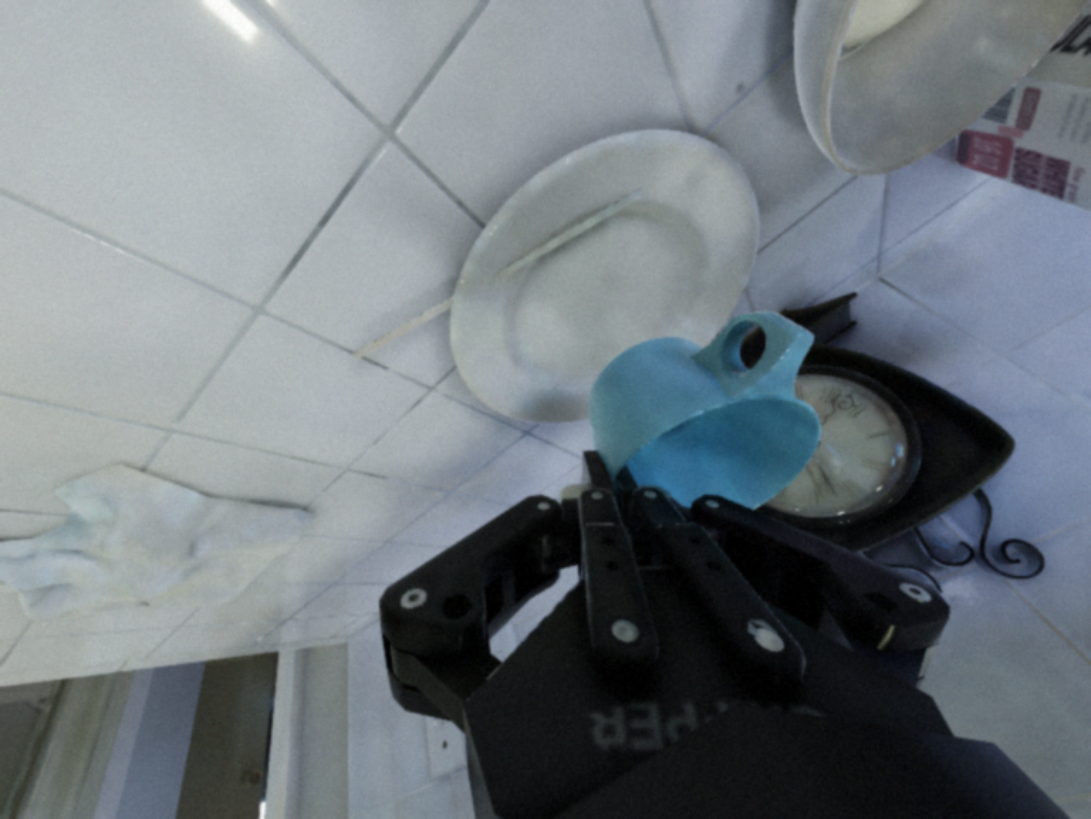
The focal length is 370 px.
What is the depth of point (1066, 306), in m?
0.277
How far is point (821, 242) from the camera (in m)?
0.296
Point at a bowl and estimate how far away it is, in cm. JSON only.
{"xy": [885, 110], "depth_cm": 19.1}
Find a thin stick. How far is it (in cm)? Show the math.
Position in the image: (532, 253)
Edge pixels: (491, 279), (643, 191)
Apparent size = sqrt((643 - 491)**2 + (279 - 191)**2) = 176 px
Actual size ~ 9.1 cm
Distance = focal length * actual size / apparent size = 370 * 9.1 / 176 = 19.1 cm
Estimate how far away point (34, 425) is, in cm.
20.3
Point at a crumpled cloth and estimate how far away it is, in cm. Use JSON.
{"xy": [74, 566], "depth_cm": 27.6}
